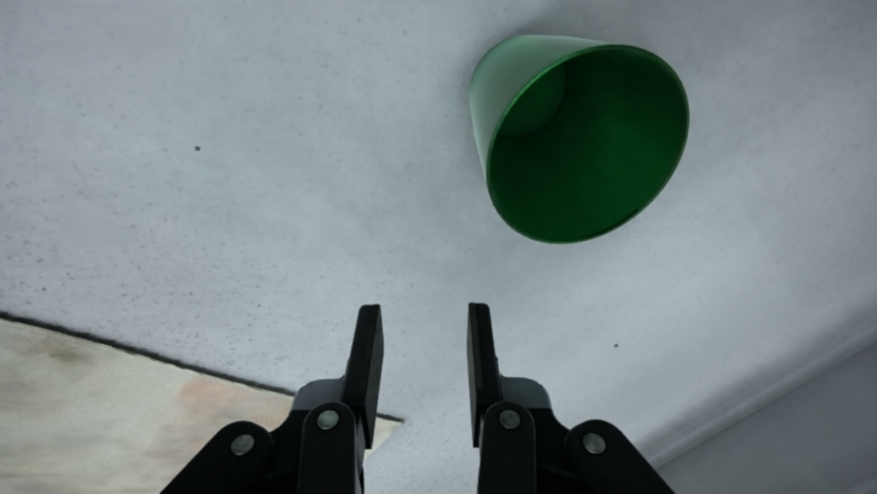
Question: is the green cup near (533,124) on the gripper's right side
Answer: yes

Question: is the point at (542,211) on the gripper's right side
Answer: yes

Question: is the point at (662,16) on the gripper's right side
Answer: yes

Question: is the point at (103,32) on the gripper's right side
Answer: no

Question: How far must the end effector move forward until its tips are level with the point at (662,16)? Round it.
Answer: 15cm

Question: Determine if the end effector, advanced 7cm along its pointing direction, would still be short of the green cup near (533,124).
Answer: yes

Question: How far away from the viewer does the point at (103,32) sit? Round it.
Answer: 19cm

